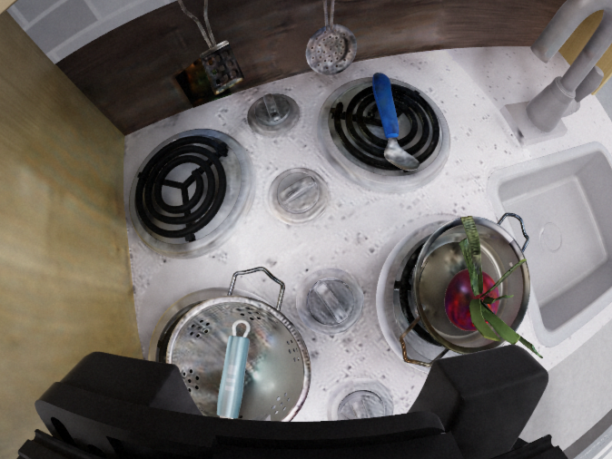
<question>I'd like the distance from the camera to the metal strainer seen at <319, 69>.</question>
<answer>roughly 22.8 cm</answer>
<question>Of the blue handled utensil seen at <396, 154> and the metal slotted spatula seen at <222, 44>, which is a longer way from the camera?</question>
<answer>the blue handled utensil</answer>
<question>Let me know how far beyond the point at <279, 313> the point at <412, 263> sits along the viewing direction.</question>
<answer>roughly 4.1 cm</answer>
